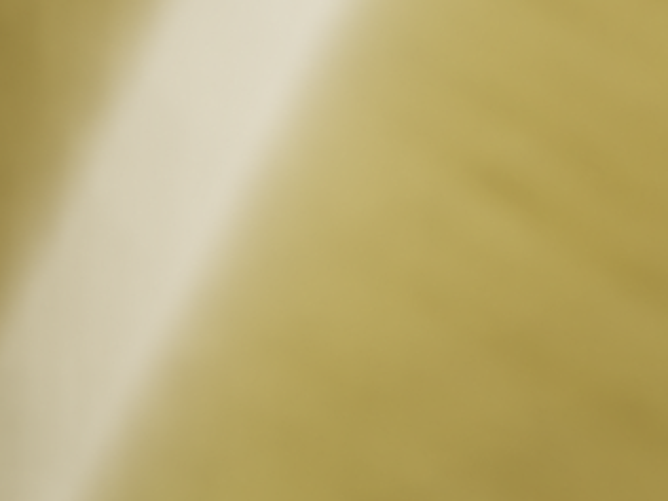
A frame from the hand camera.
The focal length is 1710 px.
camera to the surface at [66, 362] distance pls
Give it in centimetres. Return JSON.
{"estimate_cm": 13.8}

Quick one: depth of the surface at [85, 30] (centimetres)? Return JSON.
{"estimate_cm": 13.6}

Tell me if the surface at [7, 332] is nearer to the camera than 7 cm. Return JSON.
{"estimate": false}

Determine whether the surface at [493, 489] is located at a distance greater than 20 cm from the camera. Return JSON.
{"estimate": false}

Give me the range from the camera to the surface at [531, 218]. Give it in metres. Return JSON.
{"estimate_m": 0.144}

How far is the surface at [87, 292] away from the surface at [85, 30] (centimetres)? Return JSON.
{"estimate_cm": 2.1}

